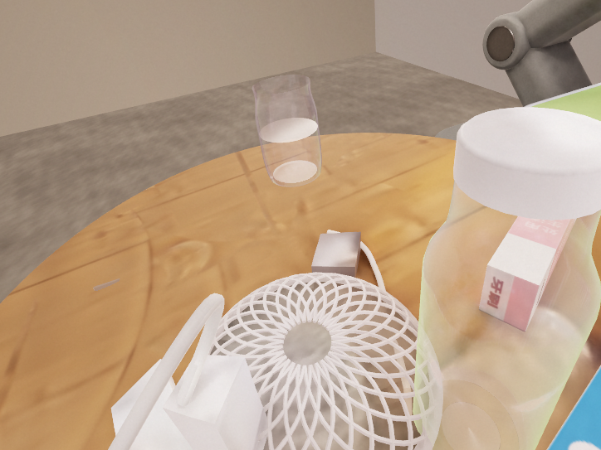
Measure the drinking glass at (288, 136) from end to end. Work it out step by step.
Physical size: about 15.2 cm
Edge pixels: (279, 76), (297, 186)
Size in pixels = sqrt((297 - 279)^2 + (186 - 76)^2) = 111 px
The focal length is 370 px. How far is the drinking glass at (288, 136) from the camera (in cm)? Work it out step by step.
Distance from the camera = focal length * physical size / size in pixels = 370 * 15.2 / 111 = 50.7 cm
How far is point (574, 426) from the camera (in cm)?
18.1
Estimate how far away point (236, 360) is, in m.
0.19
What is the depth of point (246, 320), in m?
0.31
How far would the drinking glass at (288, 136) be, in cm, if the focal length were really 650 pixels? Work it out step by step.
Distance from the camera = focal length * physical size / size in pixels = 650 * 15.2 / 111 = 89.0 cm
